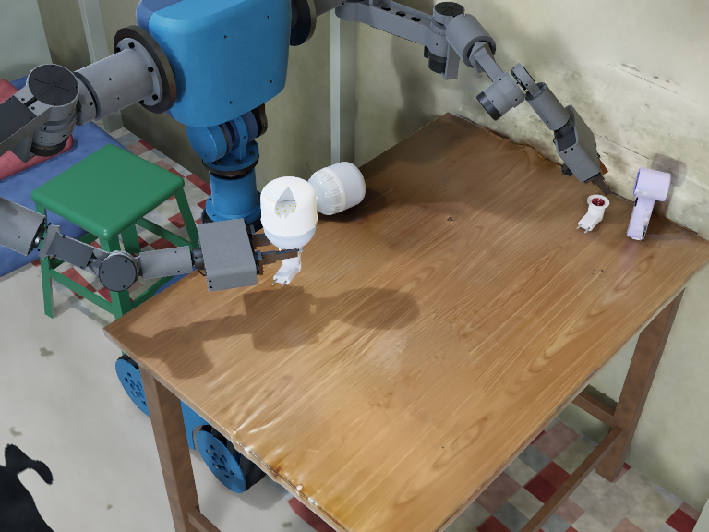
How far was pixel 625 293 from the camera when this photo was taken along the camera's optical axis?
174.6 cm

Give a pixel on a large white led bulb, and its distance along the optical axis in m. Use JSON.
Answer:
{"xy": [338, 181], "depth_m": 1.850}

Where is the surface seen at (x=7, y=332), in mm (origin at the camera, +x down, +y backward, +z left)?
(197, -2708, 1022)

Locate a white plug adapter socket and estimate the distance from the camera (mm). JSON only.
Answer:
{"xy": [590, 219], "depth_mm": 1884}

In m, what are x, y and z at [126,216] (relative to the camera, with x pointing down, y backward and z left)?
(-0.129, -2.394, 0.593)

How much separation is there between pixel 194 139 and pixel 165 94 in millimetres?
247

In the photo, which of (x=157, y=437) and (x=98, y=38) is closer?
(x=157, y=437)

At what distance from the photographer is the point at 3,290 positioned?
2.840m

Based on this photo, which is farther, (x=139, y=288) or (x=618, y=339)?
(x=139, y=288)

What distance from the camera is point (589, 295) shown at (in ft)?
5.712

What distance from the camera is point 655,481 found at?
234.3cm

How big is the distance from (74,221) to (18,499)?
2.345 feet

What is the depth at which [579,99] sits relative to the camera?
1921mm

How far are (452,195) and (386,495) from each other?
766 mm

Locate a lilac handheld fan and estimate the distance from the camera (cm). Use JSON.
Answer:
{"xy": [648, 179], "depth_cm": 175.6}

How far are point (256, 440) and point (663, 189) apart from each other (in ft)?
2.959

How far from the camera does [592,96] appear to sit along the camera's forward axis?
1895mm

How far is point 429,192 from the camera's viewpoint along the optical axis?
1970 mm

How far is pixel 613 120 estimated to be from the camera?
1886mm

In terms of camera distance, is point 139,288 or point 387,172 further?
point 139,288
